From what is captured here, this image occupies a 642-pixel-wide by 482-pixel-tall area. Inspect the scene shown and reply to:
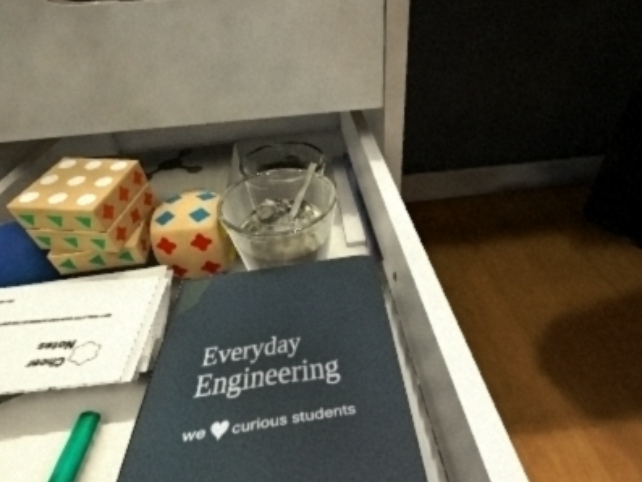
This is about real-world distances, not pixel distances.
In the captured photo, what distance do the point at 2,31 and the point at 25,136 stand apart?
7.4 centimetres

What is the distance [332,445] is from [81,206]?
199 mm

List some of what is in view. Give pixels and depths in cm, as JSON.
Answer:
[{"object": "closed top drawer", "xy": [170, 70], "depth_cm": 27.6}, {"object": "cube puzzle", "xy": [60, 202], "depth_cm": 24.2}, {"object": "white paper", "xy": [75, 322], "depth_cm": 23.3}]

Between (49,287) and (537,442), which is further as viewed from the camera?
(537,442)

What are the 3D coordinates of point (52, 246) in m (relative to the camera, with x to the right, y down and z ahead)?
(-0.177, 0.004, 0.265)

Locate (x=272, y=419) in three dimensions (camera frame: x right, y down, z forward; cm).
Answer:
(-2.2, 8.4, 18.0)

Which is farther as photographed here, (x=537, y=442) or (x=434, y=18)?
(x=434, y=18)

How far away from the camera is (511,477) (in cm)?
12.4

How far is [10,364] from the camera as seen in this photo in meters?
0.212

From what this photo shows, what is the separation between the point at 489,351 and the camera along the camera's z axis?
775 millimetres

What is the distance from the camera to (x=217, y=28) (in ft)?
0.854

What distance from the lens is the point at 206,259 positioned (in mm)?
282

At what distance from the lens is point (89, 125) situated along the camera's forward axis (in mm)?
298

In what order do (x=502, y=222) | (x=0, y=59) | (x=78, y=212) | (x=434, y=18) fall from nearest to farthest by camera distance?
(x=78, y=212) < (x=0, y=59) < (x=434, y=18) < (x=502, y=222)

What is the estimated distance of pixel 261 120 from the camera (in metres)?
0.492

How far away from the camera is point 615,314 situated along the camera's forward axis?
0.809 metres

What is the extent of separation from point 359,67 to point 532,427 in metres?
0.694

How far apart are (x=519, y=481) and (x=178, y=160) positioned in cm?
36.5
